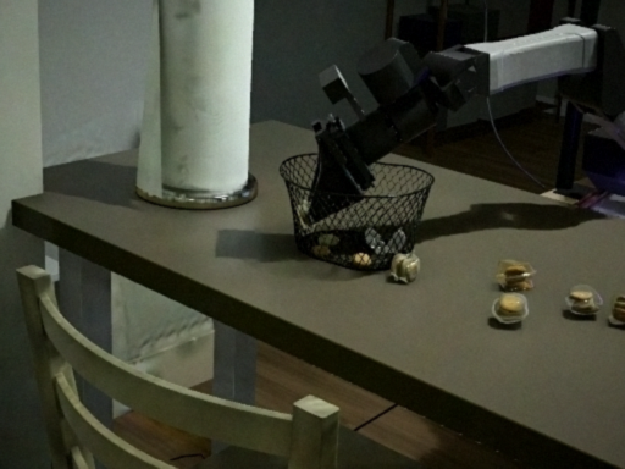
the white paper towel roll seen at (197, 34) compared to the pale wooden chair seen at (151, 395), nearer: pale wooden chair
camera depth of the black mesh basket seen at (304, 242) (feet): 4
distance from camera to the point at (161, 183) (feet): 5
point-to-point distance the white paper towel roll seen at (197, 34)–the pale wooden chair seen at (151, 395) (feet): 2
